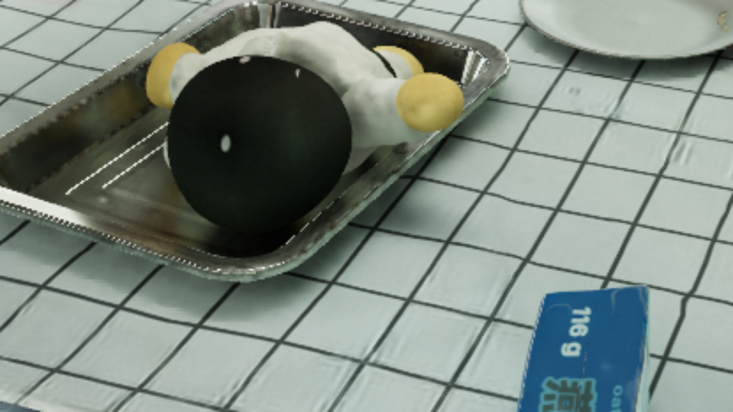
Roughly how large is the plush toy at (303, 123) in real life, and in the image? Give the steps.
Physical span ≈ 12.9 cm
Edges: (164, 147), (462, 96)
Apparent span = √((462 − 164)² + (147 − 96)²) = 302 px
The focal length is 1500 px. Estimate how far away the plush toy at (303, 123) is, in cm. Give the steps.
Depth = focal length × physical span / apparent span = 1500 × 12.9 / 302 = 64.1 cm
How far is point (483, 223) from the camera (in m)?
0.674
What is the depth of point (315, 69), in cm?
66.5
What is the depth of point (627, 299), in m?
0.540
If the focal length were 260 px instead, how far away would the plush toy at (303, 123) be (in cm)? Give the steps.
Depth = focal length × physical span / apparent span = 260 × 12.9 / 302 = 11.1 cm
